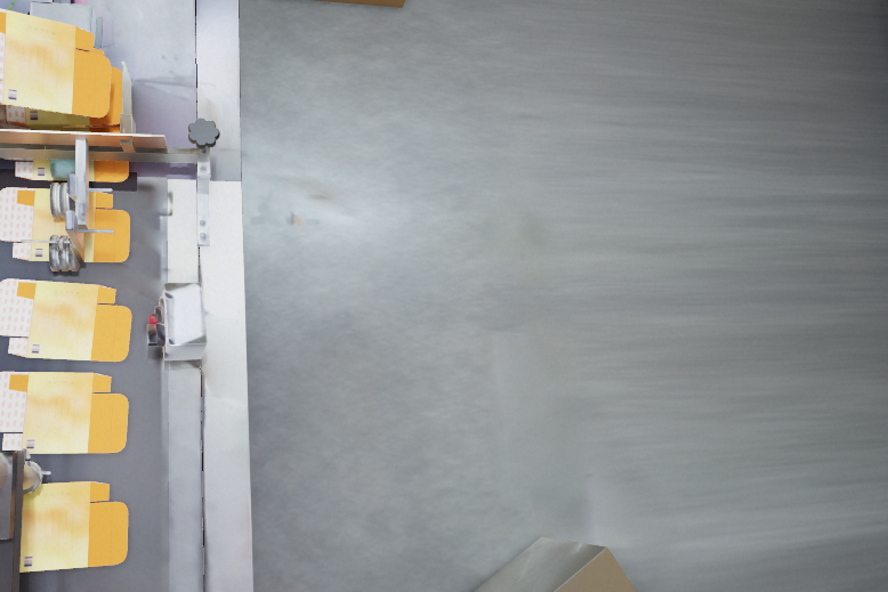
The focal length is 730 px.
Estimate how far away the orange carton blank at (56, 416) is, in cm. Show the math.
Real size ~ 12.2 cm
Endpoints: (56, 371), (56, 453)
Apparent size = 453 - 371 = 82 px
Distance = focal length * real size / apparent size = 730 * 12.2 / 82 = 108.6 cm
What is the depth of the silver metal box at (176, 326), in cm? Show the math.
Real size ~ 11.6 cm
Endpoints: (176, 282), (176, 360)
Apparent size = 360 - 282 = 78 px
Distance = focal length * real size / apparent size = 730 * 11.6 / 78 = 108.6 cm
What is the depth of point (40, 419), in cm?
109.6
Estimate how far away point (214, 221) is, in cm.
123.3
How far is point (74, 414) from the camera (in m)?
1.109
